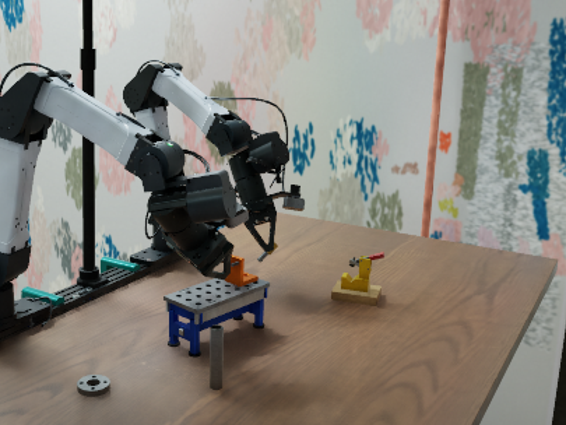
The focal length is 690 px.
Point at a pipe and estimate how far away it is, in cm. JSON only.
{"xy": [217, 336], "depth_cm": 102.4}
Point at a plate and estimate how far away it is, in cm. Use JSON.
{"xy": [200, 292], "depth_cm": 119.6}
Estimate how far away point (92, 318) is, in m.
1.31
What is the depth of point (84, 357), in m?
1.15
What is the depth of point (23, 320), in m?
1.23
